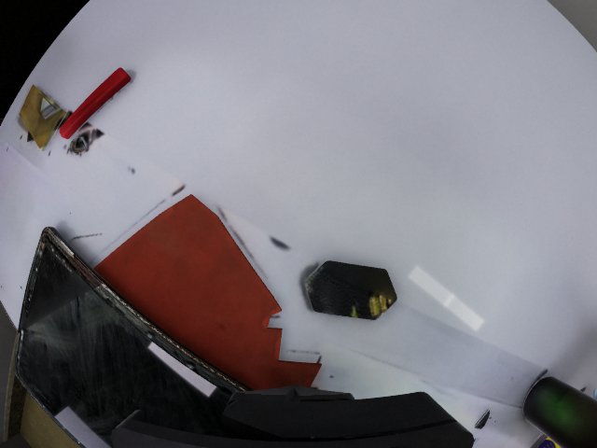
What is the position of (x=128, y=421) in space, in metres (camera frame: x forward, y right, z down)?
(0.057, -0.048, 0.056)

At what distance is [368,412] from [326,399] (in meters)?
0.015

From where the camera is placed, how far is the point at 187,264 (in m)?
0.157

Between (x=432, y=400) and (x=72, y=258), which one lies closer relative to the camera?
(x=432, y=400)

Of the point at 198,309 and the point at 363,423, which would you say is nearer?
the point at 363,423

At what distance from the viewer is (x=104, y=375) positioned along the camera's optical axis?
0.474 ft

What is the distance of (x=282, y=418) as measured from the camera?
7.3 centimetres

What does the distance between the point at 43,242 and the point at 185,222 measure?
12.6 centimetres

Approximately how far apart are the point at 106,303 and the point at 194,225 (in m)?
0.079

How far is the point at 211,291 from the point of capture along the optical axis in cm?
15.5

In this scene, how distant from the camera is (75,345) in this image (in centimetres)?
14.6

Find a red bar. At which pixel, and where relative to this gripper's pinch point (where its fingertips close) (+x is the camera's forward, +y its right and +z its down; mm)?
(105, 92), offset (12, -140, -199)

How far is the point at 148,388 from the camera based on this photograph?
143 millimetres

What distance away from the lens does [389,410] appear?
72 mm

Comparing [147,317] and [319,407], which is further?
[147,317]

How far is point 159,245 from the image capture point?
0.518 ft

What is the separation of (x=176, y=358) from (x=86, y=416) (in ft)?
0.395

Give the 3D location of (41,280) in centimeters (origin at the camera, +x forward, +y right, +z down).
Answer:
(15.0, -19.4, 4.3)
